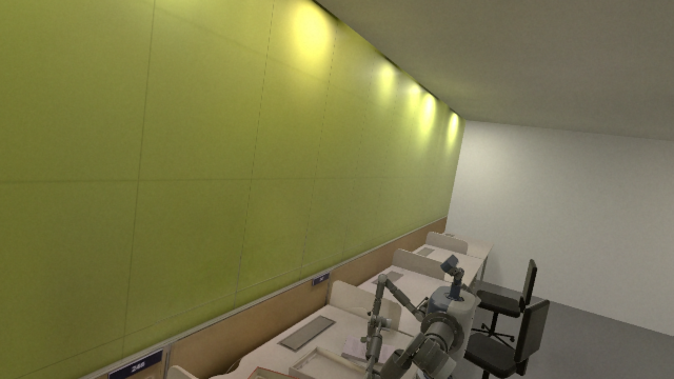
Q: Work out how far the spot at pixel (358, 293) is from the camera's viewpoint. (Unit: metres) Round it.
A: It's roughly 2.7 m from the lens.
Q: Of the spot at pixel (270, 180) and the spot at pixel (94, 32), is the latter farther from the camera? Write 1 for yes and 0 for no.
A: 0
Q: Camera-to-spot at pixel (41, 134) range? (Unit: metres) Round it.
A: 1.0 m.
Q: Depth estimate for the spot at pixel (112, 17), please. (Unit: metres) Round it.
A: Estimated at 1.2 m.
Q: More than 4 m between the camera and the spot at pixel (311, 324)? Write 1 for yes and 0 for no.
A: 0
